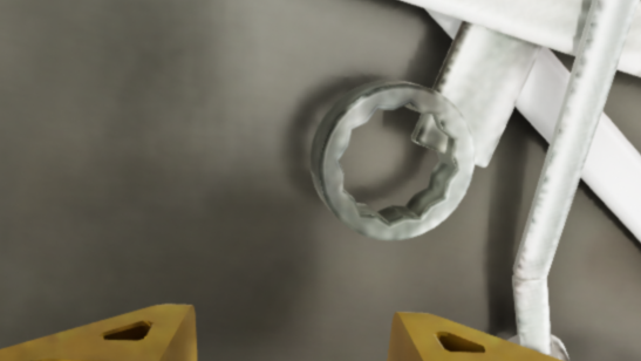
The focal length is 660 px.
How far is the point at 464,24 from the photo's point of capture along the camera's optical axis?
6.03 inches

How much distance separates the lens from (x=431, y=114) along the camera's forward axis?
15.2 cm

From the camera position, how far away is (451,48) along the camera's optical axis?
155 millimetres

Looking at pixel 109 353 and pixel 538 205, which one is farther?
pixel 538 205

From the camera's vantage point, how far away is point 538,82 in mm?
167

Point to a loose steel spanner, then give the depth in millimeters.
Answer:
(472, 58), 154 millimeters

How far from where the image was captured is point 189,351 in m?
0.095

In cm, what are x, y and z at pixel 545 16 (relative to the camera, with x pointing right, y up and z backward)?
(4.9, 3.6, -14.7)

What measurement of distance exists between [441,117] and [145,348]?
9.5 centimetres

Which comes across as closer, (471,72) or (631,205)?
(471,72)

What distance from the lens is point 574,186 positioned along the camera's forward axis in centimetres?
16.5

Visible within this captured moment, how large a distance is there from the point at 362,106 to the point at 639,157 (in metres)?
0.083

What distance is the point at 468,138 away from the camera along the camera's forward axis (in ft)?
0.510

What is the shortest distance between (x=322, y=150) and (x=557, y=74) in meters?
0.064

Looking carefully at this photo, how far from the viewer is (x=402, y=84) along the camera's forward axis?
0.149m

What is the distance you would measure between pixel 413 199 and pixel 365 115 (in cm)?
2.9

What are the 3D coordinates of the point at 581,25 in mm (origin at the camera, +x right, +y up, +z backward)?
(58, 34, -148)

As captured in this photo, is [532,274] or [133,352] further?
[532,274]
